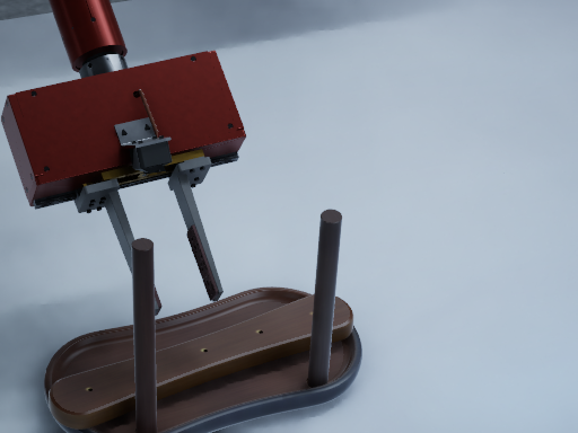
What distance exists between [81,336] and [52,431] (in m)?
0.090

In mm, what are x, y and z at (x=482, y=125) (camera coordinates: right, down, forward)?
(175, -82, 1801)

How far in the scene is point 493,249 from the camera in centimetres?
164.5

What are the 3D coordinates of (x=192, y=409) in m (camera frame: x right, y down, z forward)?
(-0.070, 0.141, 1.450)

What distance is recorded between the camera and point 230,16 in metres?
1.954

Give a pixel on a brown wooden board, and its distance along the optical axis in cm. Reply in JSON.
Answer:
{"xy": [207, 358], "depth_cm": 146.6}

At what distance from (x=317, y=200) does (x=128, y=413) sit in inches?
12.95

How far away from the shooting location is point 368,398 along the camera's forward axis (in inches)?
58.51

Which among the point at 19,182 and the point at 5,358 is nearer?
the point at 5,358

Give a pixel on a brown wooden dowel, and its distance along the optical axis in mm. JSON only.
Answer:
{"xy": [329, 253], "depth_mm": 1379}

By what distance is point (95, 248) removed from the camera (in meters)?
1.633

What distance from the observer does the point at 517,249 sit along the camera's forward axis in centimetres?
164.6

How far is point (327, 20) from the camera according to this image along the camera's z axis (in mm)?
1951

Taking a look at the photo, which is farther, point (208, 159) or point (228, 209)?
point (228, 209)

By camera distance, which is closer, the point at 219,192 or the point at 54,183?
the point at 54,183

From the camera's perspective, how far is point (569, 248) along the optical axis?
1649 millimetres

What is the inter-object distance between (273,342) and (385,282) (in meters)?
0.156

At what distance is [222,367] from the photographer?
4.805 ft

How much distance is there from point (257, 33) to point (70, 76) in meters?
0.194
